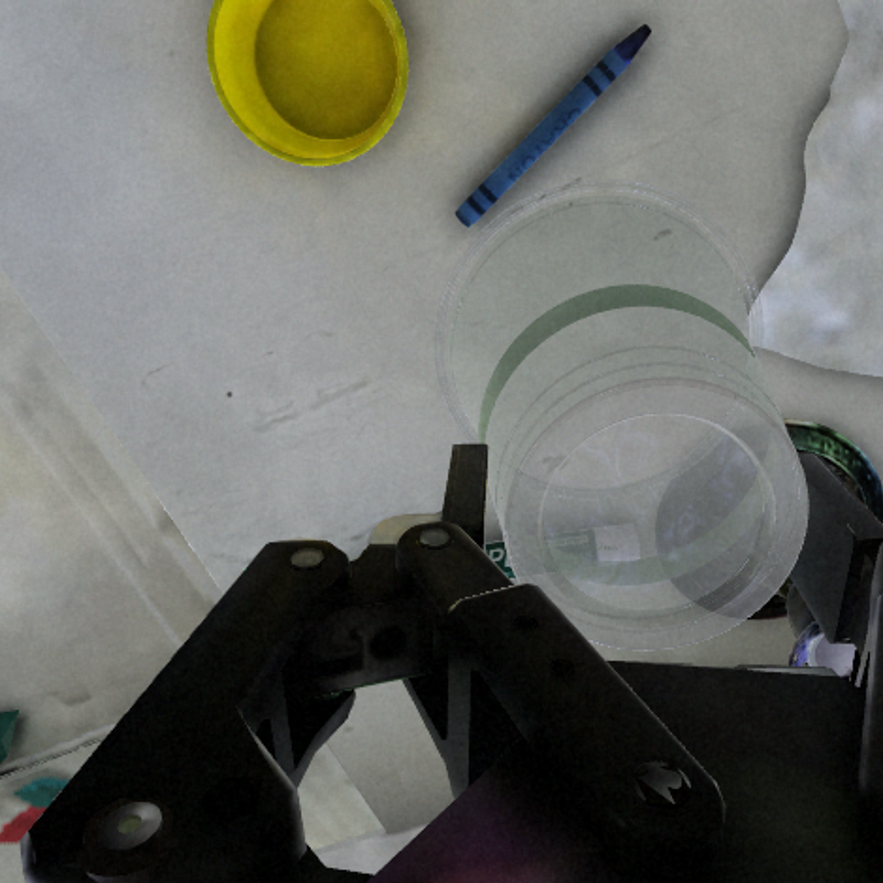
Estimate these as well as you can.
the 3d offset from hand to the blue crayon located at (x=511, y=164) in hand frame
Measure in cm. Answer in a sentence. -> Travel 2.4 centimetres left, 5.5 centimetres up and 12.9 centimetres forward.
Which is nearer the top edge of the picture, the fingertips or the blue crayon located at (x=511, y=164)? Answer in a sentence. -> The blue crayon located at (x=511, y=164) is closer to the top edge than the fingertips.
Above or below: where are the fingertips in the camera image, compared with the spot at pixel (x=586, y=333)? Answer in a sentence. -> In the camera image, the fingertips are below the spot at pixel (x=586, y=333).
